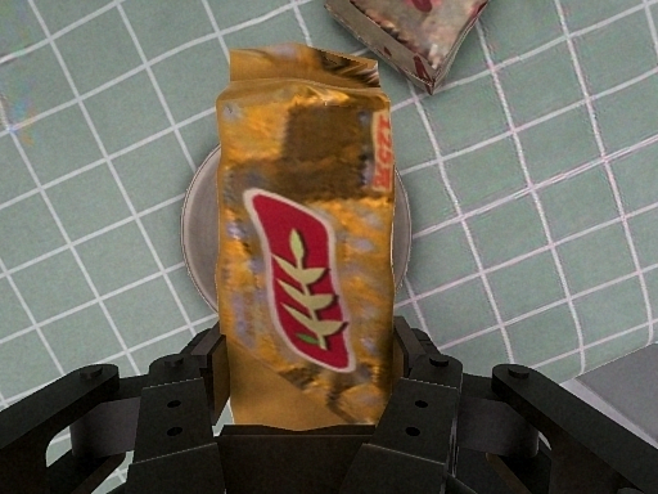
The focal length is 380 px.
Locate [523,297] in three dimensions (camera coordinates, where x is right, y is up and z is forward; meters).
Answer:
(0.128, -0.033, 0.251)

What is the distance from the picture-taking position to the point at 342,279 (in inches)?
4.86

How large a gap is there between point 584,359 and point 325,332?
8.99 inches

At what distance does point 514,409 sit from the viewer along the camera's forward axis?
0.087 meters

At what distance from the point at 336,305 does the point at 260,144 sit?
0.056 meters

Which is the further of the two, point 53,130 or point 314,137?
point 53,130

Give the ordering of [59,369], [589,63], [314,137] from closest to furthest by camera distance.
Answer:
[314,137] < [589,63] < [59,369]

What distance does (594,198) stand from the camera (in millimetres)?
241

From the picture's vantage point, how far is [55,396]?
0.277 ft

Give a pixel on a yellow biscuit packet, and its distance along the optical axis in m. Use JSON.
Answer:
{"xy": [311, 138], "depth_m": 0.117}

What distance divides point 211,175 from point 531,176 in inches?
7.77

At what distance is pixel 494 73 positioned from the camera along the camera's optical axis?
0.229 meters

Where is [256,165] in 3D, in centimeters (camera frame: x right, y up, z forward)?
(-2.3, 2.5, 11.8)

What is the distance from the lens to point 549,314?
0.252 meters

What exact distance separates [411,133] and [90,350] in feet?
0.833

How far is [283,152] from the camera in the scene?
117 mm

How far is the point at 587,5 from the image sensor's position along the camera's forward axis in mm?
224

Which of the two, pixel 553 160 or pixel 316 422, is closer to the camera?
pixel 316 422
